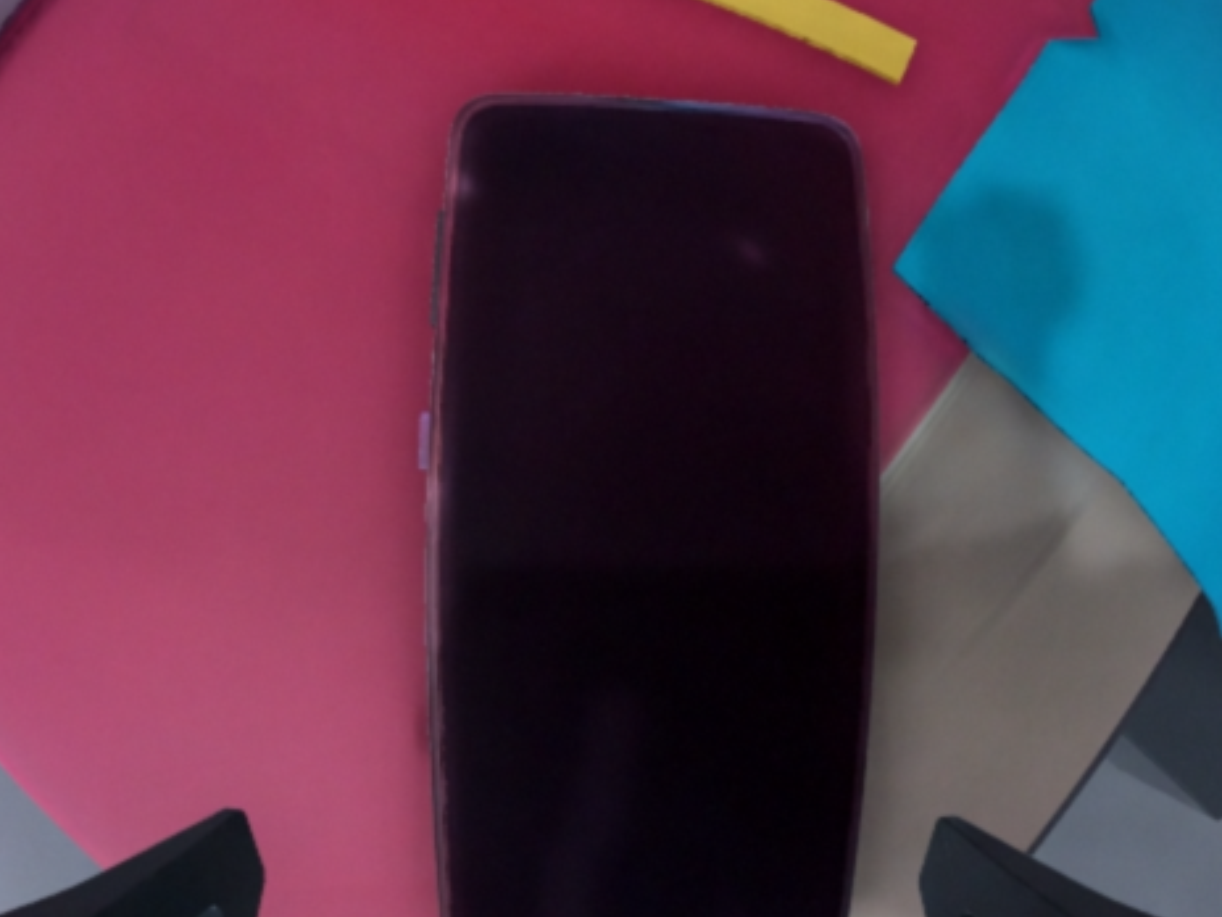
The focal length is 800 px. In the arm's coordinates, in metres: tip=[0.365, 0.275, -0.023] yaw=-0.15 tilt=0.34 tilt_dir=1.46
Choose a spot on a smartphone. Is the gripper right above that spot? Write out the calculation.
Smartphone: pixel (675, 670)
Where the gripper would land: (595, 782)
Offset right in the picture: about 0.014 m
Offset up in the picture: about 0.021 m
Picture right, in the arm's axes = (cos(yaw), sin(yaw)) = (cos(-0.15), sin(-0.15)) = (0.989, -0.149)
Picture up, in the arm's axes = (-sin(yaw), cos(yaw)) = (0.149, 0.989)
Move = offset right * picture right + offset up * picture up = 0.014 * (0.989, -0.149) + 0.021 * (0.149, 0.989) = (0.017, 0.019) m
New position = tip + move = (0.365, 0.275) + (0.017, 0.019) = (0.382, 0.294) m
Length of the move = sqrt(0.017^2 + 0.019^2) = 0.025 m
Lined up (within 0.02 m)? 0.025 >= 0.02, so no
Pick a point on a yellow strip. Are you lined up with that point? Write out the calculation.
Yellow strip: pixel (804, 11)
Where the gripper would land: (595, 782)
Offset right in the picture: about 0.039 m
Offset up in the picture: about 0.155 m
Picture right, in the arm's axes = (cos(yaw), sin(yaw)) = (cos(-0.15), sin(-0.15)) = (0.989, -0.149)
Picture up, in the arm's axes = (-sin(yaw), cos(yaw)) = (0.149, 0.989)
Move = offset right * picture right + offset up * picture up = 0.039 * (0.989, -0.149) + 0.155 * (0.149, 0.989) = (0.062, 0.147) m
New position = tip + move = (0.365, 0.275) + (0.062, 0.147) = (0.427, 0.422) m
Length of the move = sqrt(0.062^2 + 0.147^2) = 0.160 m
Lined up (within 0.02 m)? 0.160 >= 0.02, so no
